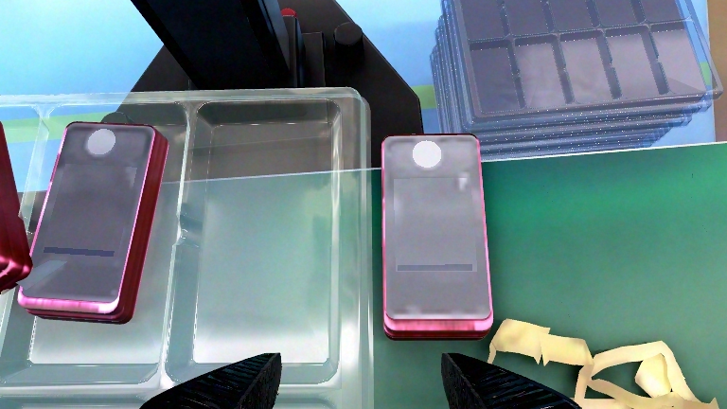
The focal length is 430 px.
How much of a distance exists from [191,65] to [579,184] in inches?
21.89

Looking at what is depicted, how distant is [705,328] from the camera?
214 millimetres

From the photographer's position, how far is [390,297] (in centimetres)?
20.6

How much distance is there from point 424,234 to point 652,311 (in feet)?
0.41

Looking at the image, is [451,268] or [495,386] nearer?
[495,386]

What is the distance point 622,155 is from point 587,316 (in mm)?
94

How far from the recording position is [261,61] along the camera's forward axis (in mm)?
608

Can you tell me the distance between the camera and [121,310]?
213 millimetres

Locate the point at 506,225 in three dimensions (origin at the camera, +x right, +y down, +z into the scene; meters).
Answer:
(0.078, 0.012, 0.232)

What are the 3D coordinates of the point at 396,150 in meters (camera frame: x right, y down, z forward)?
(0.017, -0.029, 0.227)

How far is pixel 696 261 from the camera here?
0.22 meters

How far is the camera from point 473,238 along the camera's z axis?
8.37 inches

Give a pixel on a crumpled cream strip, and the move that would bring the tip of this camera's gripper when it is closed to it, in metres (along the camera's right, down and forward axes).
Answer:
(682, 391), offset (0.154, 0.030, 0.037)

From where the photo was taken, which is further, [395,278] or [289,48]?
[289,48]

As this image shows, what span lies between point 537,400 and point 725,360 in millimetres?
162

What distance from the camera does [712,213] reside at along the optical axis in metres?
0.23

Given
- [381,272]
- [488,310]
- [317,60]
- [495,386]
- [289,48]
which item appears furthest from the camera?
[317,60]

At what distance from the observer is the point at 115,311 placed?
21.0 centimetres
